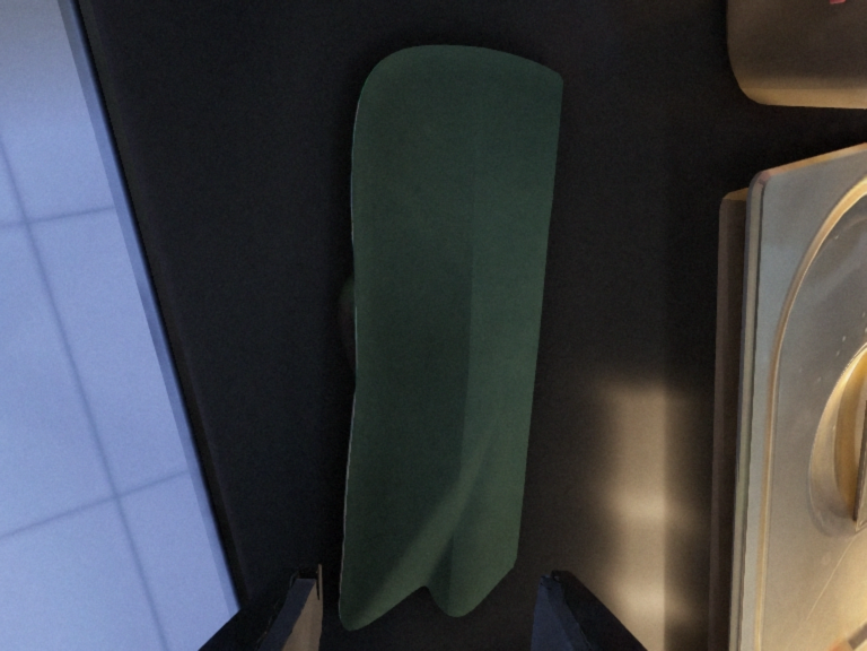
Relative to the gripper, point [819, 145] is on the right.
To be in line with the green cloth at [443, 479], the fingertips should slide 0.3 cm to the right.
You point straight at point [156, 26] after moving 6.7 cm to the left and 7.5 cm up.
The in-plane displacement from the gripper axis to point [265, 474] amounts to 5.2 cm to the left and 5.0 cm down.
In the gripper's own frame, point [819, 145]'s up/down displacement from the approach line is 2.7 cm up.
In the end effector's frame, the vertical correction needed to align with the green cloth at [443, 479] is 6.3 cm down.
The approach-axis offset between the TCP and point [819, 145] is 25.6 cm.
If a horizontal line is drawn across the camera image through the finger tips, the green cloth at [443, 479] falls above it.
